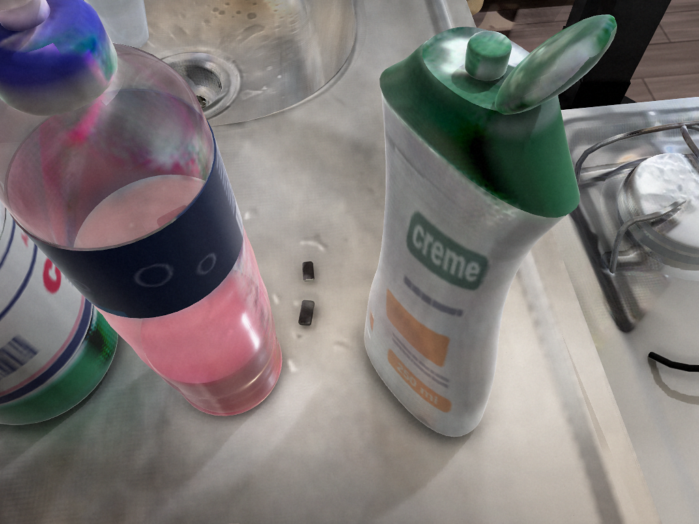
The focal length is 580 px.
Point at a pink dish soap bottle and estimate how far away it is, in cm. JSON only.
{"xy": [103, 223], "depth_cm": 15.2}
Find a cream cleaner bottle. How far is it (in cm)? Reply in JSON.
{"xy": [426, 300], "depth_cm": 21.5}
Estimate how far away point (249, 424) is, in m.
0.31
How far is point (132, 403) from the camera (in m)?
0.32
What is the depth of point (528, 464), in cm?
29.8
